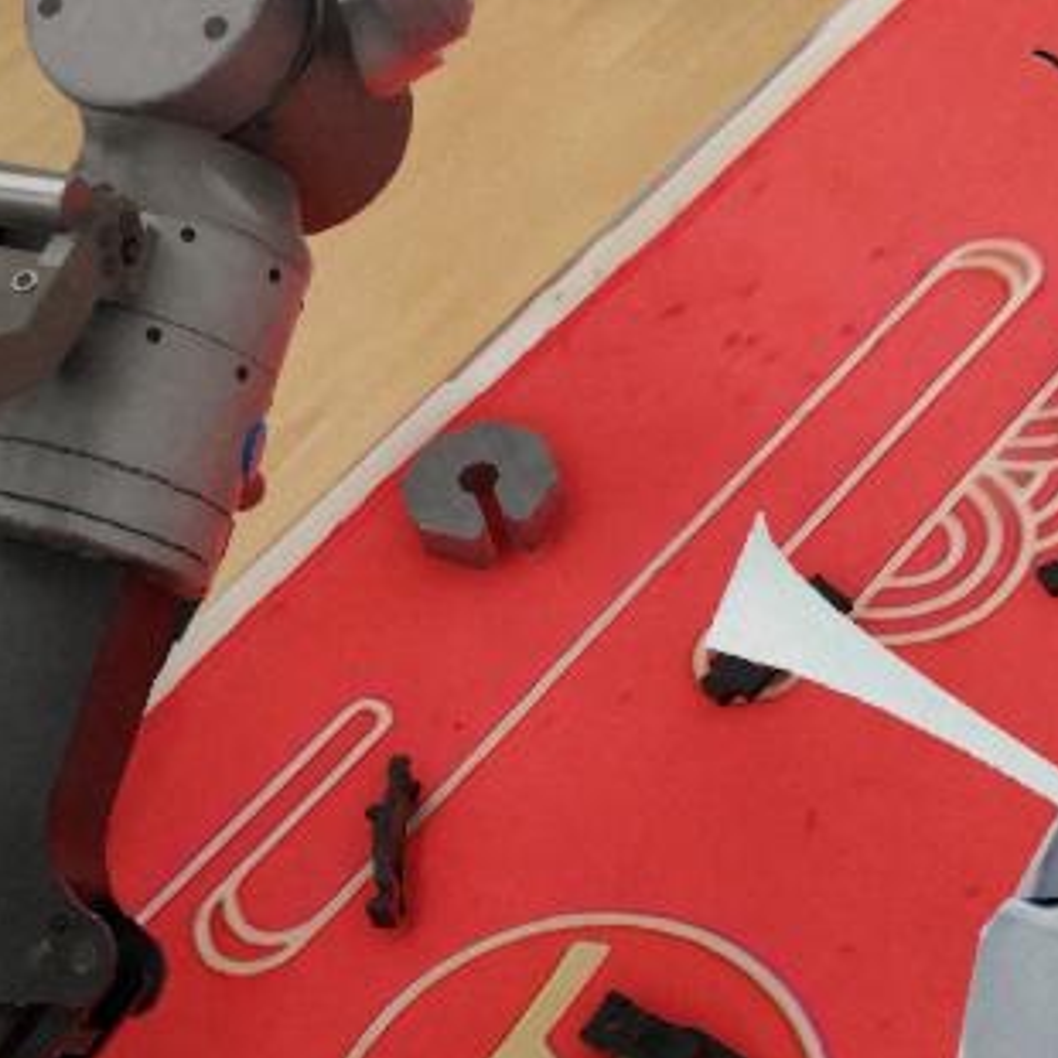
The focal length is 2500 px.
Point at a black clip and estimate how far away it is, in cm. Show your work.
Location: (387, 885)
Edge pixels: (376, 927), (400, 754)
Size in pixels = √((400 - 376)² + (927 - 754)²) = 175 px
Physical size ≈ 5.4 cm
Depth = focal length · physical size / size in pixels = 2500 · 5.4 / 175 = 77.1 cm
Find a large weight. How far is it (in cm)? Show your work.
Location: (493, 469)
Edge pixels: (413, 520), (555, 468)
Size in pixels = √((555 - 413)² + (520 - 468)²) = 151 px
Physical size ≈ 4.9 cm
Depth = focal length · physical size / size in pixels = 2500 · 4.9 / 151 = 81.1 cm
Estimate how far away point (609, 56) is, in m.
2.305
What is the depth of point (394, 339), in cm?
207.5
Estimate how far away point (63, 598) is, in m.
0.517
